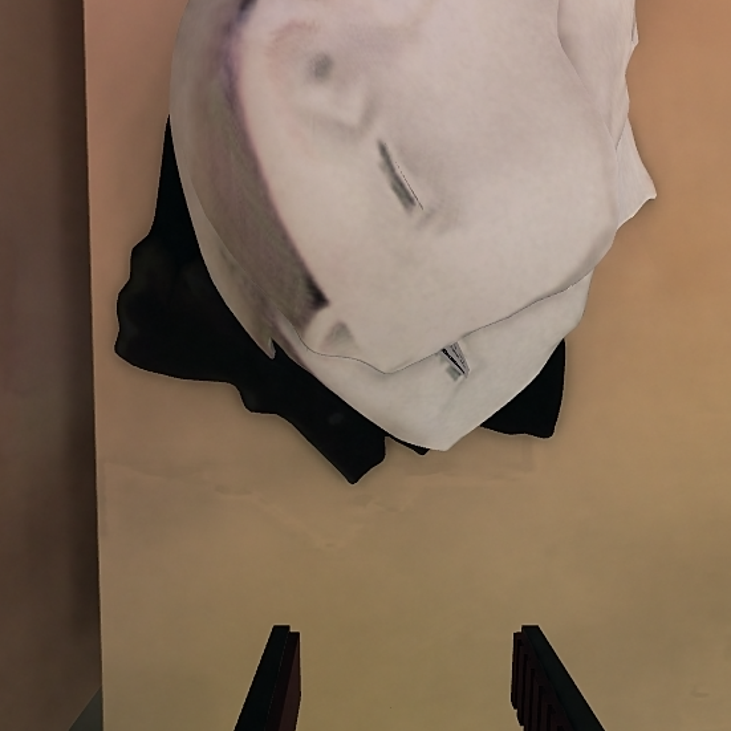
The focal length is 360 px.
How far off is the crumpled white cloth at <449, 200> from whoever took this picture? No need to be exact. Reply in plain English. Looks like 14 centimeters.
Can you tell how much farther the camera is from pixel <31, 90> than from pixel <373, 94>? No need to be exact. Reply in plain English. I'd say 20 centimeters.
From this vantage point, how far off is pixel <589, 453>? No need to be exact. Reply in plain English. 27 centimeters, roughly.
